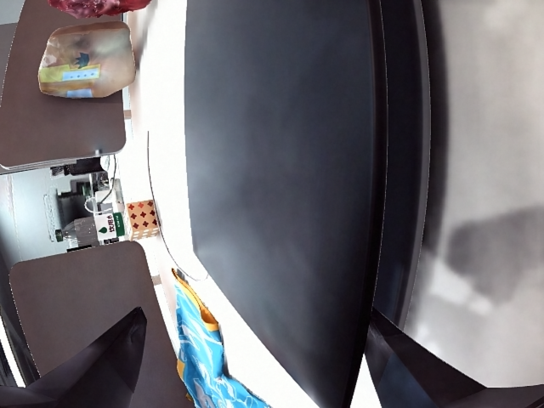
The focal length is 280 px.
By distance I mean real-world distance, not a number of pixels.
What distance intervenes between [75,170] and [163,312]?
0.99 metres

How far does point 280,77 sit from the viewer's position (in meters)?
0.11

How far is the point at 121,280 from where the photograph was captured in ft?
1.75

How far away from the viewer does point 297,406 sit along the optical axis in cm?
24.5

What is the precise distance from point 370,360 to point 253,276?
0.09 metres

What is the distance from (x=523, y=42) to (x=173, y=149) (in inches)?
15.83

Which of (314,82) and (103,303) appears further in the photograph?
(103,303)

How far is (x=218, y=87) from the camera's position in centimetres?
17.7

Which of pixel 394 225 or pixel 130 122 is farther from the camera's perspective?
pixel 130 122

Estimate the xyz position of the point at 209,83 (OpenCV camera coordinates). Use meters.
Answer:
(-0.046, -0.089, 0.192)

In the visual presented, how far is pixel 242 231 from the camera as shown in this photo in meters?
0.17

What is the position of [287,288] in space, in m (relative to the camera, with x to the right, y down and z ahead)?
(0.007, 0.039, 0.126)

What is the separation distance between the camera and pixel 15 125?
42.9cm

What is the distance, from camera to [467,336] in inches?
4.42

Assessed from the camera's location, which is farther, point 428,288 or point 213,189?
point 213,189

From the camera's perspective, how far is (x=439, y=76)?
0.11 metres

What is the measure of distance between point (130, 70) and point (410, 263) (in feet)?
2.08
